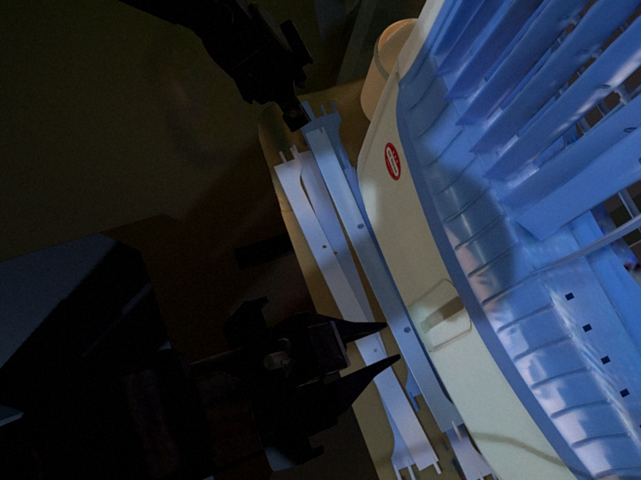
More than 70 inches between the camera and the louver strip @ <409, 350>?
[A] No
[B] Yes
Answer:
[A]
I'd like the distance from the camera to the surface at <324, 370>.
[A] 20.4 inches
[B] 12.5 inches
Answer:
[B]
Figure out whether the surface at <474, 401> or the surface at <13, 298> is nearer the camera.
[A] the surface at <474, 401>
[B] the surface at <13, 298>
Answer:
[A]
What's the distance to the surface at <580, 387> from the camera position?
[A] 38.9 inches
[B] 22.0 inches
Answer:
[B]
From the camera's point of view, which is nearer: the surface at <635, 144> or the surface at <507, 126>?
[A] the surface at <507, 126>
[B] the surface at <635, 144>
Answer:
[B]
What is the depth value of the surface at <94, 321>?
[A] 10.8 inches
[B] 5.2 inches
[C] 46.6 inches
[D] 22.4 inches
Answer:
[C]
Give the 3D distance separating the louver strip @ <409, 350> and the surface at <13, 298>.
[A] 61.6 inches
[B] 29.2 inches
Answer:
[B]
